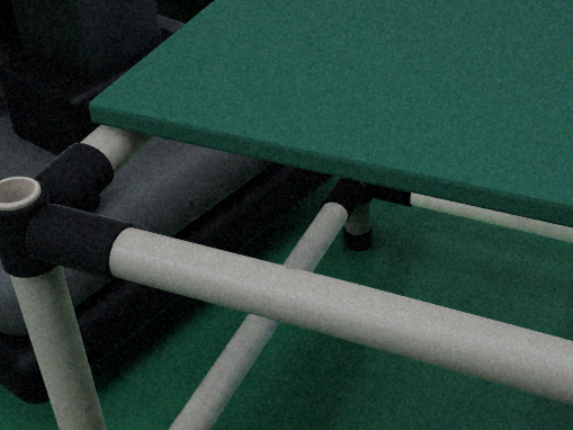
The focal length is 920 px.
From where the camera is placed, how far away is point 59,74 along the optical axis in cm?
90.1

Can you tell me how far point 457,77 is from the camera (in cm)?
56.3

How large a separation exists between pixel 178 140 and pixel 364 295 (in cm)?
17.3

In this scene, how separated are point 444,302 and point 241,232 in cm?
23.7

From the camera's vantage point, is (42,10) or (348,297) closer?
(348,297)

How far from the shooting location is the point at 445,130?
516 mm

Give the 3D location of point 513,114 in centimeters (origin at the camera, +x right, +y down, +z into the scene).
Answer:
(13.2, -5.8, 52.5)

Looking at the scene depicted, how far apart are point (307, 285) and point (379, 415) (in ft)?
1.599

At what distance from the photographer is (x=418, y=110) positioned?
534 mm

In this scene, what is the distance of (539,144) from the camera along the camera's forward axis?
19.63 inches

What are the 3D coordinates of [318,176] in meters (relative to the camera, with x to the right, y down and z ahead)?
(0.038, -0.046, 1.093)

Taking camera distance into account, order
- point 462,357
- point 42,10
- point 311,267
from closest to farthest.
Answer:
point 462,357
point 42,10
point 311,267

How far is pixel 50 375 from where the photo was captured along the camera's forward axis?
22.76 inches

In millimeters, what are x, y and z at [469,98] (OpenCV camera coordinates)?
(109, -69, 542)

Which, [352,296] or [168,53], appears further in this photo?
[168,53]

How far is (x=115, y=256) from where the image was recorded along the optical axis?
0.482 m

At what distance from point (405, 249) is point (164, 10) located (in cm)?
79.0

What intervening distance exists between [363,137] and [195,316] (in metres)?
0.553

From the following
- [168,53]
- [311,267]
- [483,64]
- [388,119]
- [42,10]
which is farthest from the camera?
[311,267]

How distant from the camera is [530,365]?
40.1 centimetres

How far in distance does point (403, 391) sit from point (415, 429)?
4.8 centimetres

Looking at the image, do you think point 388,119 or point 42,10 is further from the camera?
point 42,10

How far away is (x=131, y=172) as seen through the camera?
2.987 feet
